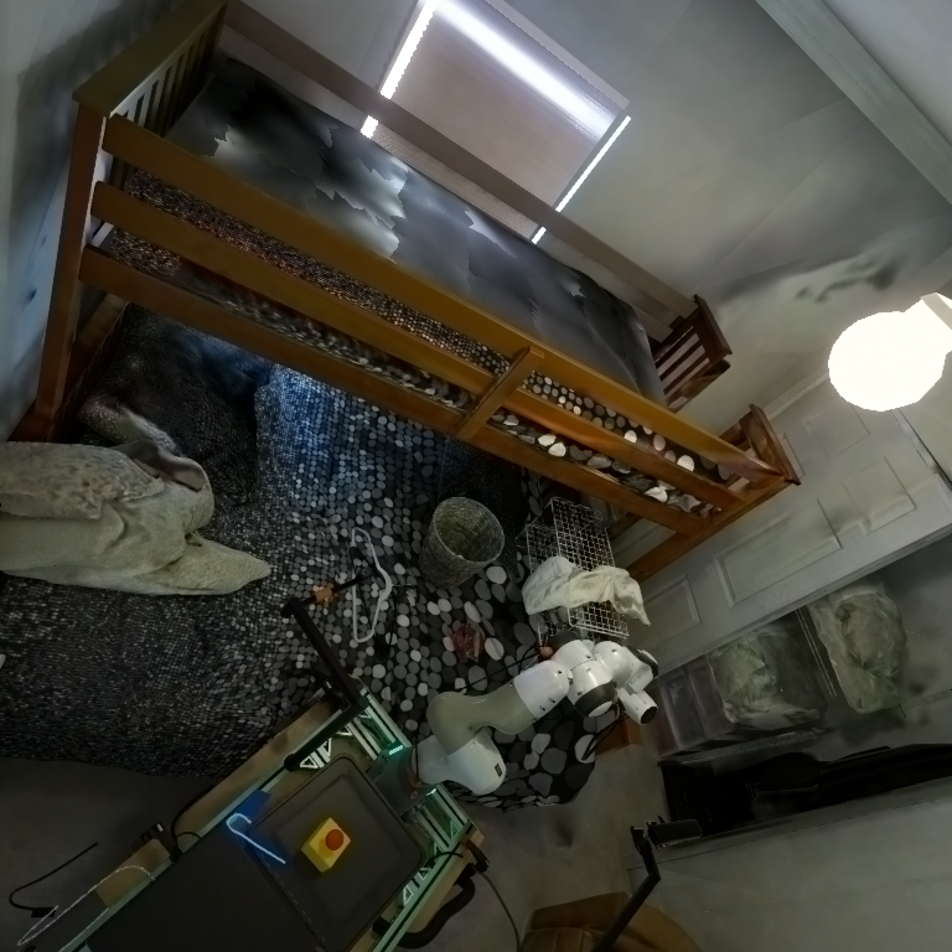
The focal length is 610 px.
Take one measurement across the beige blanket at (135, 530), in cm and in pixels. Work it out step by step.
Physical size ≈ 44.6 cm
Edge pixels: (135, 441), (135, 593)
Size in pixels = 593 - 441 = 152 px
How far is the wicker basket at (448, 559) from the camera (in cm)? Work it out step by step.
Physical size ≈ 34.2 cm
Edge pixels: (448, 588), (478, 502)
Size in pixels = √((478 - 448)² + (588 - 502)²) = 91 px
Distance = focal length · physical size / size in pixels = 610 · 34.2 / 91 = 229.3 cm
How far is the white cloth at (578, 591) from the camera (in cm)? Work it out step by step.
Physical size ≈ 42.3 cm
Edge pixels: (525, 581), (643, 605)
Size in pixels = √((643 - 525)² + (605 - 581)²) = 120 px
Distance = focal length · physical size / size in pixels = 610 · 42.3 / 120 = 215.0 cm
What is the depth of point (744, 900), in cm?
242.7
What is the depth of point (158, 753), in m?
1.839
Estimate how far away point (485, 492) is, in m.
2.546
